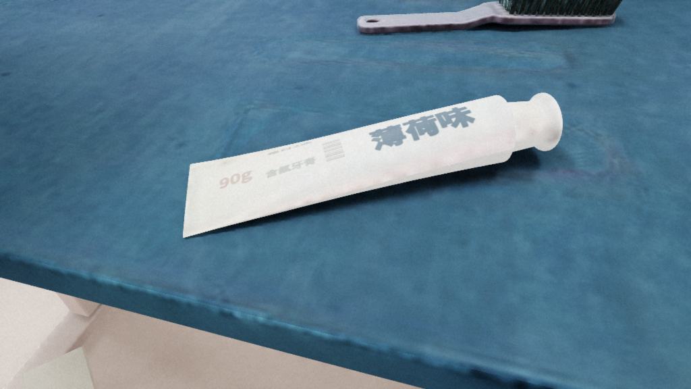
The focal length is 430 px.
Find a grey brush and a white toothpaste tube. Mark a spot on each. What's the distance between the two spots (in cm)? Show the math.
Grey brush: at (420, 21), depth ~ 35.3 cm
White toothpaste tube: at (294, 166), depth ~ 20.3 cm
Difference in the image plane ~ 15.4 cm
Depth difference = 35.3 - 20.3 = 15.0 cm
Straight-line distance = sqrt(difference in the image plane**2 + depth difference**2) = sqrt(15.4**2 + 15.0**2) = 21.5 cm
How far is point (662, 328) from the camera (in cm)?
15.2
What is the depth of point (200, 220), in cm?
19.4
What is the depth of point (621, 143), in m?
0.23
